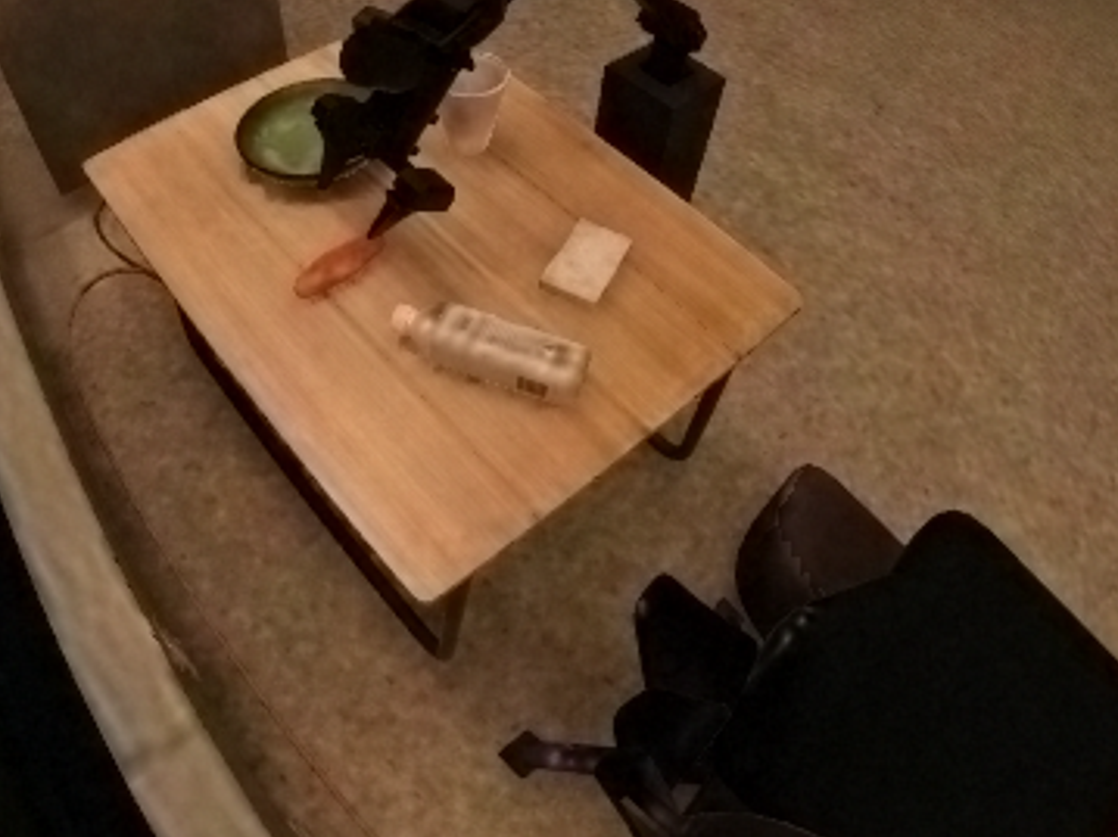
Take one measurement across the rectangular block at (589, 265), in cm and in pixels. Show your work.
Actual size: about 7.1 cm
Endpoints: (561, 249), (613, 279)
Size in pixels = sqrt((613 - 561)^2 + (279 - 249)^2) = 60 px
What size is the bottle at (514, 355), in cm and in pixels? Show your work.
Actual size: about 19.7 cm
Endpoints: (406, 320), (584, 379)
Size in pixels = sqrt((584 - 406)^2 + (379 - 320)^2) = 188 px
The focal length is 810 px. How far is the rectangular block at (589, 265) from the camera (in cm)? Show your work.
Depth = focal length * actual size / size in pixels = 810 * 7.1 / 60 = 95.8 cm
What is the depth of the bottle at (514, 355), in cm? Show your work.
Depth = focal length * actual size / size in pixels = 810 * 19.7 / 188 = 84.9 cm
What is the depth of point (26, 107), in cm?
129.2
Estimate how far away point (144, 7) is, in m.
1.296
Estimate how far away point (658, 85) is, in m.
1.168
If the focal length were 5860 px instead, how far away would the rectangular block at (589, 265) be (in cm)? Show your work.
Depth = focal length * actual size / size in pixels = 5860 * 7.1 / 60 = 693.4 cm
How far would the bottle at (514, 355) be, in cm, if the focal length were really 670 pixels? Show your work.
Depth = focal length * actual size / size in pixels = 670 * 19.7 / 188 = 70.2 cm
